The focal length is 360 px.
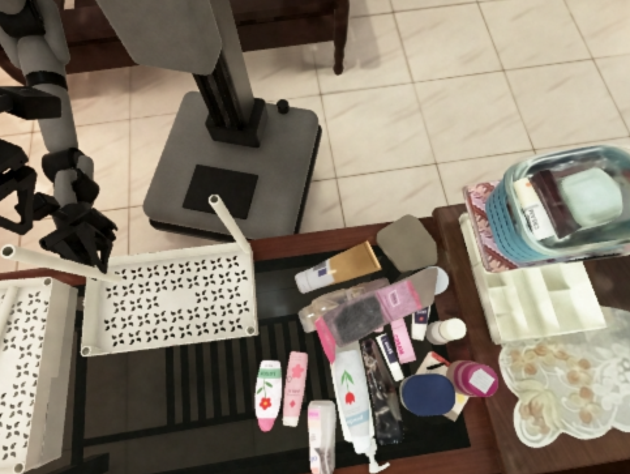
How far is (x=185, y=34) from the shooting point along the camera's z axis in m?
0.63

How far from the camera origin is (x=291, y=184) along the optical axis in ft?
3.66

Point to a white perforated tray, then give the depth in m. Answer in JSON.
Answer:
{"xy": [94, 308], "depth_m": 0.727}

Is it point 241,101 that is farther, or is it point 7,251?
point 241,101

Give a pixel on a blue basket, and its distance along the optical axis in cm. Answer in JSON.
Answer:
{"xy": [591, 192], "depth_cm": 50.3}

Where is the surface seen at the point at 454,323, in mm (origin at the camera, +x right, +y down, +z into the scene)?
(240, 149, 621)

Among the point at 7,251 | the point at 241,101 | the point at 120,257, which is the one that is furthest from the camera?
the point at 241,101

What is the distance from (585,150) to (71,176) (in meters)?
0.85

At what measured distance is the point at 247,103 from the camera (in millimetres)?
1051

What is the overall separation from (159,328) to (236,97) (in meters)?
0.61

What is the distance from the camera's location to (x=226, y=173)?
1125 mm

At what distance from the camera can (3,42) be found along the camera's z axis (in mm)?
676

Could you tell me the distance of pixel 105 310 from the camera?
739 millimetres

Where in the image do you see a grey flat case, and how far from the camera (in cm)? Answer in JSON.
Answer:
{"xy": [416, 251], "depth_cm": 76.8}

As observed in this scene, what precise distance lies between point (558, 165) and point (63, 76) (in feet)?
2.95

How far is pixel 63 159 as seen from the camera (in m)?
0.68

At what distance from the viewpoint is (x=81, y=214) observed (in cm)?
61.2

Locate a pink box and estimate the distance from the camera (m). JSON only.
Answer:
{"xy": [480, 188], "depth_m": 0.638}

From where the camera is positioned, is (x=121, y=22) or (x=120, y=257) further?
(x=120, y=257)

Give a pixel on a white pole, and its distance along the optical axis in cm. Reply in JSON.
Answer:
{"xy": [39, 259], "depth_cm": 45.6}

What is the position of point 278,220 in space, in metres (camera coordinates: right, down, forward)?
(-0.108, -0.049, 1.078)

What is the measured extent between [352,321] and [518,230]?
1.011 feet
